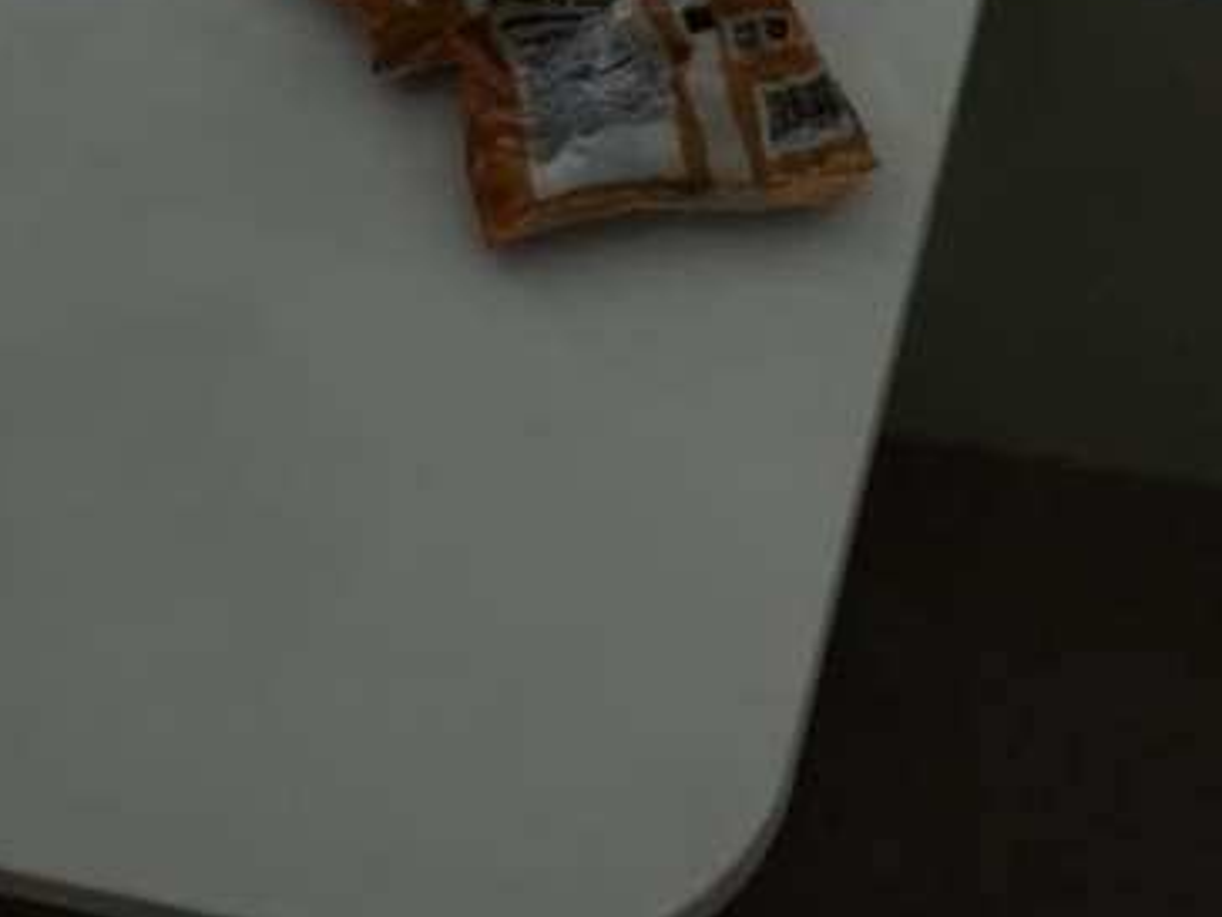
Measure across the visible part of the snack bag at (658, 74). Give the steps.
Actual size ≈ 12.4 cm
Edges: (460, 102), (818, 53)
Size in the image = √((818 − 460)² + (102 − 53)²) = 361 px
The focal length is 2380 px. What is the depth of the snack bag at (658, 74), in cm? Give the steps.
Distance from the camera = focal length × actual size / size in the image = 2380 × 12.4 / 361 = 81.8 cm
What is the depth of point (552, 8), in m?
0.85
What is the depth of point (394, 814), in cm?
63.2
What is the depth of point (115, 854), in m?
0.62
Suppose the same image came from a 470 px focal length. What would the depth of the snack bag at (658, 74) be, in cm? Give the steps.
Distance from the camera = focal length × actual size / size in the image = 470 × 12.4 / 361 = 16.1 cm
